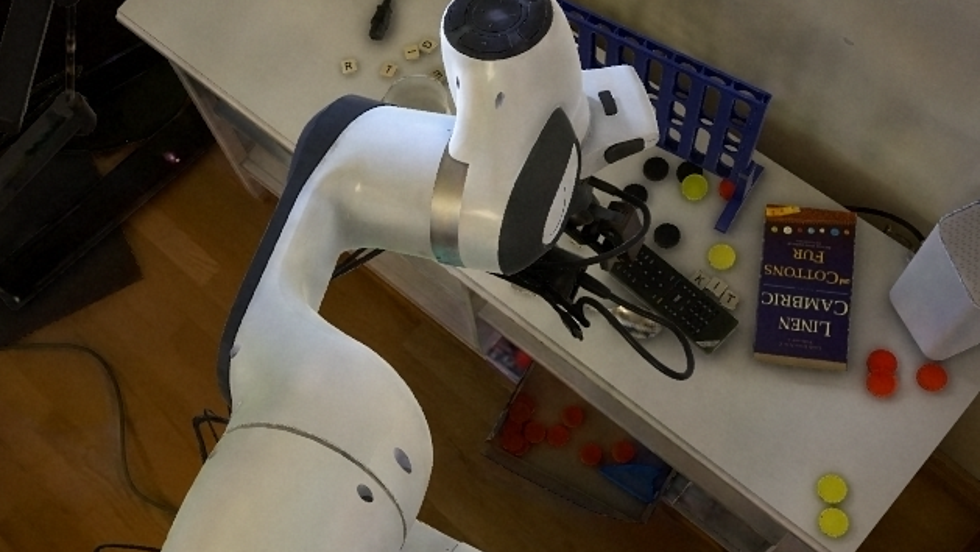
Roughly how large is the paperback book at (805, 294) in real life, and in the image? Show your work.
True span ≈ 19.5 cm
Opposite edges: (799, 366), (813, 209)
Span in the image = √((813 - 799)² + (366 - 209)²) = 158 px
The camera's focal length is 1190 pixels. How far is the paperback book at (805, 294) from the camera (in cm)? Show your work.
Distance from the camera = focal length × true span / span in the image = 1190 × 19.5 / 158 = 146.9 cm
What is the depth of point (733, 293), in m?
1.433
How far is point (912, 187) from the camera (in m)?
1.401
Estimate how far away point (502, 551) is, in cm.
199.6
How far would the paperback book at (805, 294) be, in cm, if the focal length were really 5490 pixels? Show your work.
Distance from the camera = focal length × true span / span in the image = 5490 × 19.5 / 158 = 677.6 cm
